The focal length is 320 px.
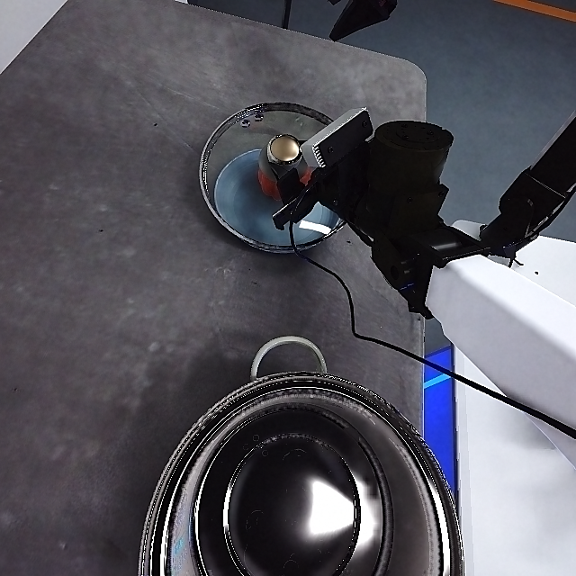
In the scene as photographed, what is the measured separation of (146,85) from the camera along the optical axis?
1.919 ft

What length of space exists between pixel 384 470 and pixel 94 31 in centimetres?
89.0

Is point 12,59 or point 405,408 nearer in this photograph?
point 405,408

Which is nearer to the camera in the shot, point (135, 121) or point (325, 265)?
point (325, 265)

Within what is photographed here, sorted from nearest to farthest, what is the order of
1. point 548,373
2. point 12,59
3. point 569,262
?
point 548,373 < point 569,262 < point 12,59

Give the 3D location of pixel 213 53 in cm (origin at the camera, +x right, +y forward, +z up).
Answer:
(-15.0, 64.4, 47.3)

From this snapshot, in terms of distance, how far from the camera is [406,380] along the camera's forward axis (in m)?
0.426

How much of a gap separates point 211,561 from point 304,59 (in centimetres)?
82.9

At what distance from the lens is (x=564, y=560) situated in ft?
1.183

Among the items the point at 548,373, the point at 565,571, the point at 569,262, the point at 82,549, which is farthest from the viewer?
the point at 569,262

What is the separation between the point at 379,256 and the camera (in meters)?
0.298

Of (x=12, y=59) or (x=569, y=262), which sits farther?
(x=12, y=59)

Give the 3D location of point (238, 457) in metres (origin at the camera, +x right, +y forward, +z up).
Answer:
(-0.051, 0.325, -0.173)

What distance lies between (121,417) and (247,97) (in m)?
0.574

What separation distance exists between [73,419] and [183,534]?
0.622 feet

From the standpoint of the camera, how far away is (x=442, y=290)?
0.809ft

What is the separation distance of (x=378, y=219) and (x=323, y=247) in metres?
0.191

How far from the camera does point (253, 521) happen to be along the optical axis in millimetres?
304

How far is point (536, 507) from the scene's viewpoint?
1.245 ft

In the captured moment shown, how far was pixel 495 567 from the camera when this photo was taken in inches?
13.87

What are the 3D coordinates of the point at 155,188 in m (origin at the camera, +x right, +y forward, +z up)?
(-0.207, 0.498, 0.155)

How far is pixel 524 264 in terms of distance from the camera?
51.9 centimetres

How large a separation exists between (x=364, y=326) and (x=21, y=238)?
489 mm
